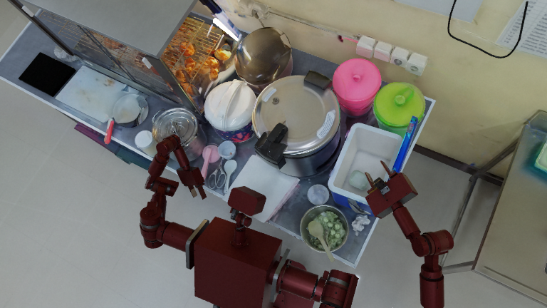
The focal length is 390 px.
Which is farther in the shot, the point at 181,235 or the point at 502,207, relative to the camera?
the point at 502,207

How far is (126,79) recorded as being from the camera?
6.895 feet

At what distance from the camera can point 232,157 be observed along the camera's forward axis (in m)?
1.962

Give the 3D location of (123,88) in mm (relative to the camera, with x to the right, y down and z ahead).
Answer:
(-846, -368, 2174)

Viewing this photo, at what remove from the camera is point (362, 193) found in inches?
70.30

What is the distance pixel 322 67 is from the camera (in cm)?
205.6

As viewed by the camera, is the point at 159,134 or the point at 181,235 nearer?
the point at 181,235

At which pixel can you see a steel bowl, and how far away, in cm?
(303, 229), 173.4 cm

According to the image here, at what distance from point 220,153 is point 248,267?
756 mm

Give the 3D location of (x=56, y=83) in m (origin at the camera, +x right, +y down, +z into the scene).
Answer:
(-1.273, -0.412, 2.262)

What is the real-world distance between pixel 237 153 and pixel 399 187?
39.27 inches

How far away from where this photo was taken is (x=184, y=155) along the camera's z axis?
1.730 meters

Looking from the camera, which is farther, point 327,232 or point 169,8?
point 327,232

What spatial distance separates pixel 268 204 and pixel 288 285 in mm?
524

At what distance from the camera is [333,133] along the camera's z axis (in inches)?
62.26

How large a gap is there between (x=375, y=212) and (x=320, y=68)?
1072 millimetres

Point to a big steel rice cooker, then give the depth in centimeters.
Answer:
(283, 113), 164.0 centimeters

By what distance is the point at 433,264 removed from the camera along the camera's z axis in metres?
1.096

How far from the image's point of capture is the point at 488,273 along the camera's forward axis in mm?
1605
